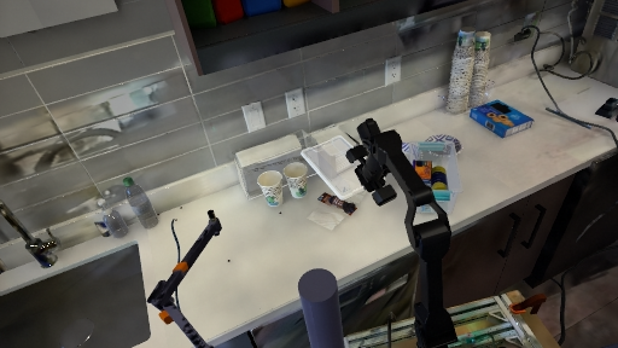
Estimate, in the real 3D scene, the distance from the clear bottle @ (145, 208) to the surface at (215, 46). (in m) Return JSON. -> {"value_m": 0.70}
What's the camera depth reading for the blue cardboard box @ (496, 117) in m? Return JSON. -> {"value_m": 1.62}
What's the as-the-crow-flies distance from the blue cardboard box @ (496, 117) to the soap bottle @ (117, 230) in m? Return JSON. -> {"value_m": 1.55}
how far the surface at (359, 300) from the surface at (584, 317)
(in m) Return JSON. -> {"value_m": 1.33}
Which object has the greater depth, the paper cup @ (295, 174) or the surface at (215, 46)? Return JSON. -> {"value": "paper cup @ (295, 174)"}
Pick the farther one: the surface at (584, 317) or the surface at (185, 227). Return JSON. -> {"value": "surface at (584, 317)"}
